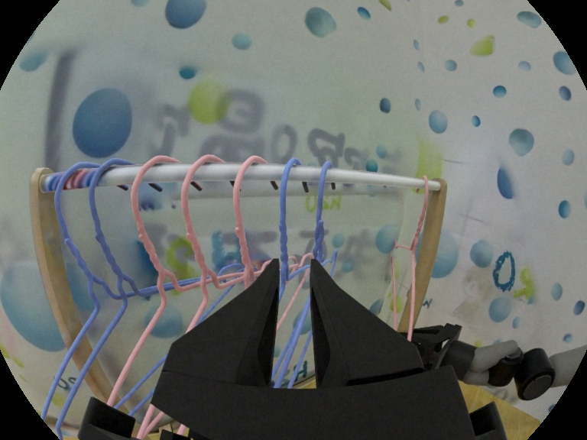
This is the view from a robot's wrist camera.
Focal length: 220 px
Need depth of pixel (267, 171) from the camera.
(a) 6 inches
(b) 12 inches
a

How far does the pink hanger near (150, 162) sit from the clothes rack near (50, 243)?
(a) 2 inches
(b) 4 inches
b

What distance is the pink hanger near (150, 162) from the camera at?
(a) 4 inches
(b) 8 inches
a

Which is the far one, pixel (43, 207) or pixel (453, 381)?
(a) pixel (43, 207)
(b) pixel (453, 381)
a

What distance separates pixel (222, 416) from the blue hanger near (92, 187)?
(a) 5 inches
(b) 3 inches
a

